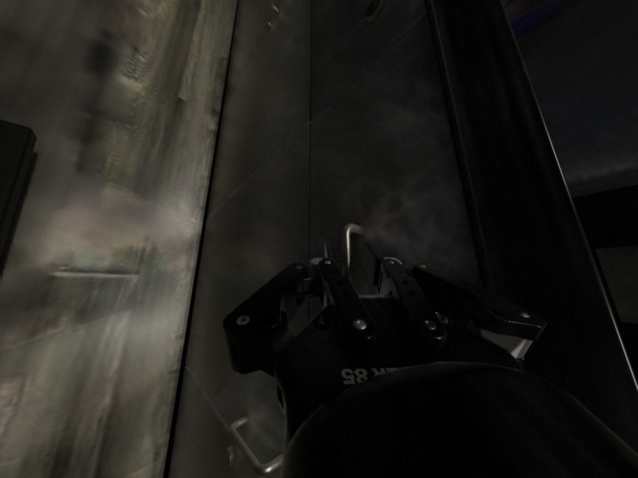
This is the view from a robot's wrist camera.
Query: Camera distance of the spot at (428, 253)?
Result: 144 millimeters
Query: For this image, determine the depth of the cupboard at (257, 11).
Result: 667 millimeters
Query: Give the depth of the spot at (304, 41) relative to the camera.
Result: 356 millimeters
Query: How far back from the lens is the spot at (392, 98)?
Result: 192 millimeters
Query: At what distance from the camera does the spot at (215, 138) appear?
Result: 805 millimeters
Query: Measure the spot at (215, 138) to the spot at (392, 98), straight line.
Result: 847 millimeters
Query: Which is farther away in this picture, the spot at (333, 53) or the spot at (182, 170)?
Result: The spot at (182, 170)
